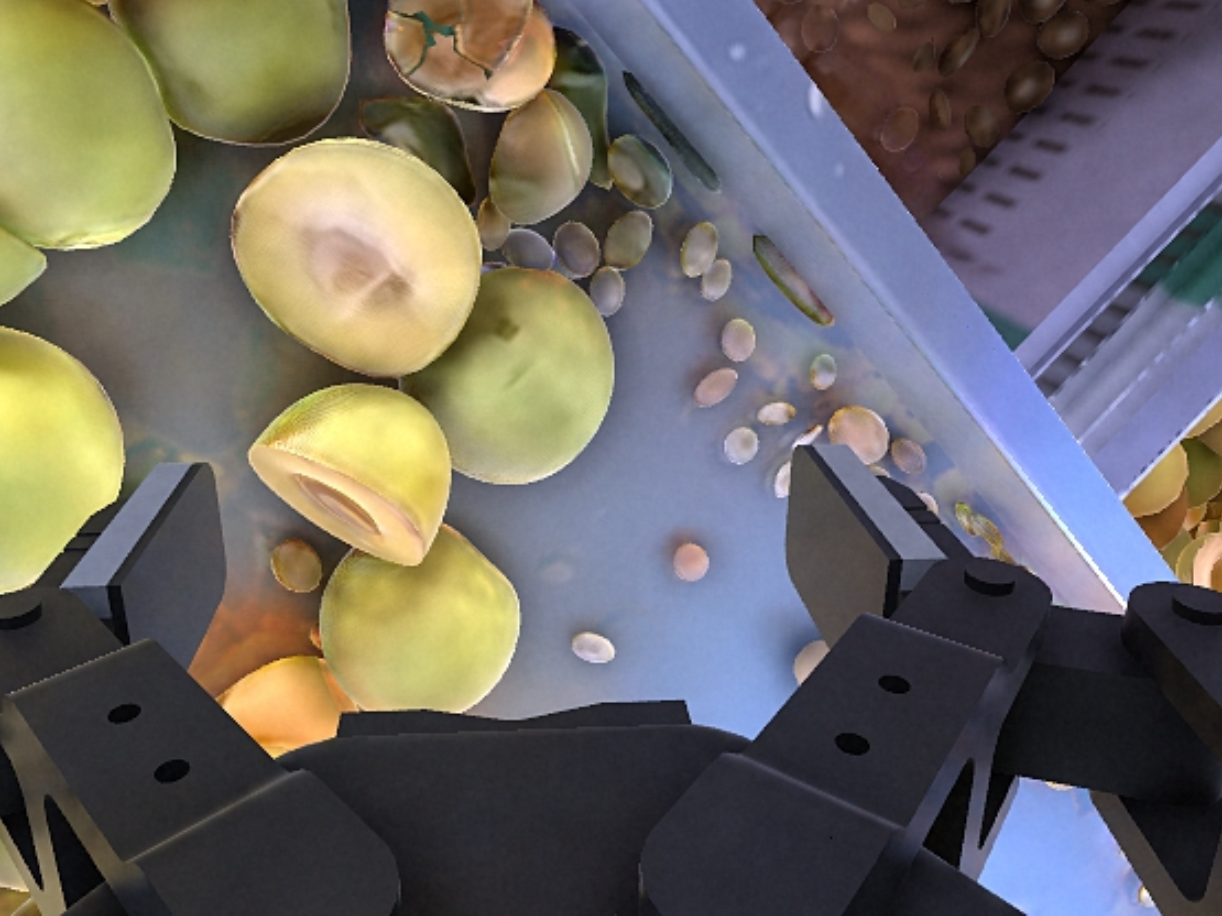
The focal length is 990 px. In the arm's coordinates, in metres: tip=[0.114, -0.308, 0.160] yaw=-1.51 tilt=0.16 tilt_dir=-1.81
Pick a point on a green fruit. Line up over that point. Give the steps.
Green fruit: pixel (269, 40)
Spot straight below the gripper: (444, 324)
Error right in the picture ≈ -0.033 m
Error up in the picture ≈ 0.063 m
Picture right, in the arm's axes = (cos(yaw), sin(yaw)) = (cos(-1.51), sin(-1.51)) = (0.061, -0.998)
Picture up, in the arm's axes = (-sin(yaw), cos(yaw)) = (0.998, 0.061)
Move = error right × picture right + error up × picture up = -0.033 × (0.061, -0.998) + 0.063 × (0.998, 0.061) = (0.061, 0.037) m
New position = tip + move = (0.114, -0.308) + (0.061, 0.037) = (0.175, -0.271) m
Distance to move = √(0.061² + 0.037²) = 0.071 m
Lined up already (within 0.02 m)? 0.071 ≥ 0.02, so no
